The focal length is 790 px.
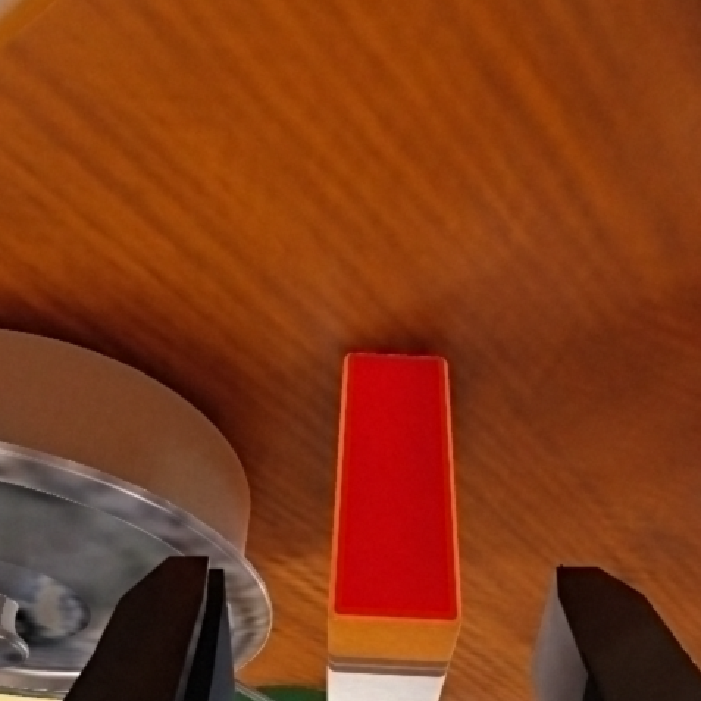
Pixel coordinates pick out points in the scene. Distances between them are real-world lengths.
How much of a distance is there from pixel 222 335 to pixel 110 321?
0.73 inches

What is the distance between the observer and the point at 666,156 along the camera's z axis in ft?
0.342

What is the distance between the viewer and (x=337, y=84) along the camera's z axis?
9.9 cm

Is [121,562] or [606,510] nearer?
[121,562]

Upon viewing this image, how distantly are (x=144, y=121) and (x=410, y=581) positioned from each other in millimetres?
70

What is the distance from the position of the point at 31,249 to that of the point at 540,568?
13.3 cm

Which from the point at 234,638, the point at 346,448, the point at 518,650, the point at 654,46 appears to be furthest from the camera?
the point at 518,650

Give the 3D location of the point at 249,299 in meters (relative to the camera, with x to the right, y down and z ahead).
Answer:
(-0.016, -0.008, 0.127)

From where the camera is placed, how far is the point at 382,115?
102 millimetres

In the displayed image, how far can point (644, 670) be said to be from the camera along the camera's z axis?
0.095 meters

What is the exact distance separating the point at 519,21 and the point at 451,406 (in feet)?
0.234

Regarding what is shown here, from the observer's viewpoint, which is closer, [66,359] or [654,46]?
[654,46]

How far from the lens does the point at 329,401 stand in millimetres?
145

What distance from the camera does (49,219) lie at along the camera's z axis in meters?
0.116

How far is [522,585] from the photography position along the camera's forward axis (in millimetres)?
194

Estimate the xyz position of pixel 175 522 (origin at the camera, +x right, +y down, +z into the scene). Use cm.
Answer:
(-2.6, 2.6, 11.9)

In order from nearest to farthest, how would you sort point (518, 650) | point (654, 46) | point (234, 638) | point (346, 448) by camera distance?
point (654, 46) → point (346, 448) → point (234, 638) → point (518, 650)

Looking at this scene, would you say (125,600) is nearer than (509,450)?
Yes

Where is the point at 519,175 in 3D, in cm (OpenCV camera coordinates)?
(2.3, -2.4, 10.7)

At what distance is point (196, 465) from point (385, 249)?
0.167ft

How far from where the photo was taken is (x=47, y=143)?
0.351ft

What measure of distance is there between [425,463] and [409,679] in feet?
0.104

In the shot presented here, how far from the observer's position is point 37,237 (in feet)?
0.390
